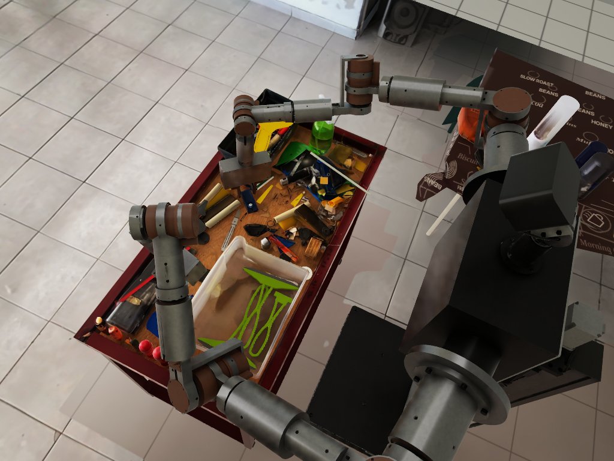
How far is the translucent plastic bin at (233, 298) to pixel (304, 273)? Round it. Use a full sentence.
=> A string stretched from the translucent plastic bin at (233, 298) to pixel (304, 273) would measure 0.2 m.
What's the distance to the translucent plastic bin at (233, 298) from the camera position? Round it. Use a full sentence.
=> Judging by eye, the translucent plastic bin at (233, 298) is 1.2 m from the camera.
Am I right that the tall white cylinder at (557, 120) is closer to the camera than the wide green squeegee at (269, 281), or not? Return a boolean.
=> false
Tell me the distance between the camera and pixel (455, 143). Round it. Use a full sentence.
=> Relative to the camera, pixel (455, 143) sits at a depth of 1.7 m.
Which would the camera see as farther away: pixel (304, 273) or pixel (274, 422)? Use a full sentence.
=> Measured from the camera, the farther of pixel (304, 273) and pixel (274, 422) is pixel (304, 273).
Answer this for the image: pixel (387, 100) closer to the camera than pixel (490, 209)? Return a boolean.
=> false
